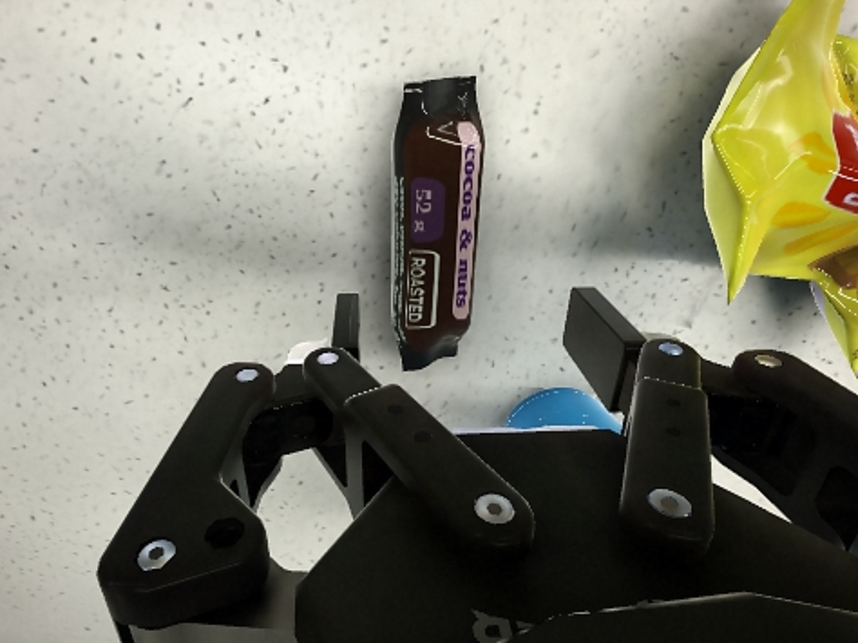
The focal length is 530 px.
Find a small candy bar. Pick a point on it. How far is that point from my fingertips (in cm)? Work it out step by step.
Where the fingertips would meet: pixel (459, 308), depth ≈ 17.4 cm
Small candy bar: pixel (422, 163), depth ≈ 20.7 cm
Forward = object depth − fingertip depth = 20.7 − 17.4 = 3.3 cm
Right of the fingertips ≈ -0.8 cm
Down from the fingertips ≈ -5.8 cm
Distance = √(forward² + right² + down²) = √(3.3² + (-0.8)² + (-5.8)²) = 6.7 cm
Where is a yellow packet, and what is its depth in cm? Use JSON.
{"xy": [775, 178], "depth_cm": 17.1}
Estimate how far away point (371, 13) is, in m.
0.203
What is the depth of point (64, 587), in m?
0.352
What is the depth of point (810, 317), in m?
0.264
